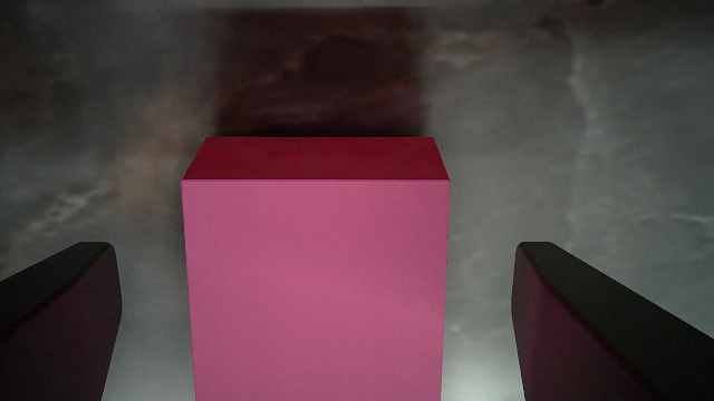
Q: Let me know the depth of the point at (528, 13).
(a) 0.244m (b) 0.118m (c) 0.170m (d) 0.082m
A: (b)
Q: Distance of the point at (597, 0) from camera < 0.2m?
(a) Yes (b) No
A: (a)
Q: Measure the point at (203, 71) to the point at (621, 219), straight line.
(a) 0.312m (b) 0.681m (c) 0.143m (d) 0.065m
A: (d)
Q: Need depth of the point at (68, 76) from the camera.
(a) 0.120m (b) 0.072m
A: (a)
